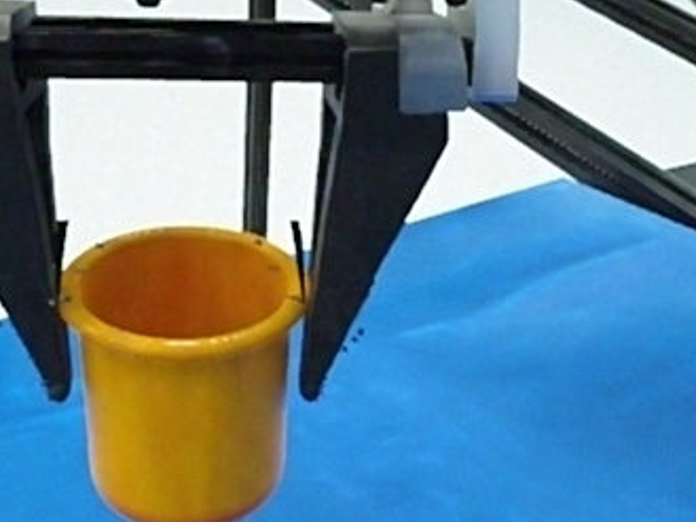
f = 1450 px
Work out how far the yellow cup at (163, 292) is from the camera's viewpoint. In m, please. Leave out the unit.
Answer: 0.38
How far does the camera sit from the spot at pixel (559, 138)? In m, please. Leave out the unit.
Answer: 0.67
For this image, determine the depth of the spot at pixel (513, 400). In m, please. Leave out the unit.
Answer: 0.51
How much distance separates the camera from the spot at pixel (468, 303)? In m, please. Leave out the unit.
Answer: 0.56
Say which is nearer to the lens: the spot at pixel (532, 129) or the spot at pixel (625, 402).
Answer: spot at pixel (625, 402)
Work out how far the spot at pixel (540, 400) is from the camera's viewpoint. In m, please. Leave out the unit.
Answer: 0.51
